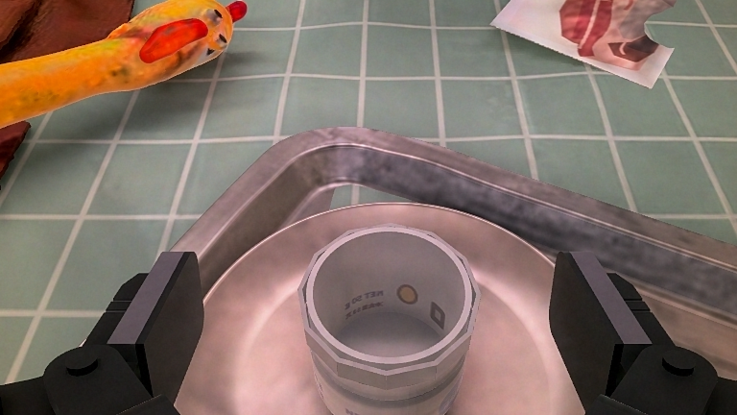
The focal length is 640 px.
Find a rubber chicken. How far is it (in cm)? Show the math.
Location: (179, 43)
Endpoints: (110, 32), (132, 90)
Apparent size = √((132 - 110)² + (90 - 32)²) = 62 px
Actual size ≈ 2.7 cm
Distance = focal length × actual size / apparent size = 640 × 2.7 / 62 = 27.9 cm
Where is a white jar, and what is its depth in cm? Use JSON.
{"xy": [367, 329], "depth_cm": 21.9}
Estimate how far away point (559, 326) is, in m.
0.146
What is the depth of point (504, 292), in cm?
23.2
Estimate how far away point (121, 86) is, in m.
0.294
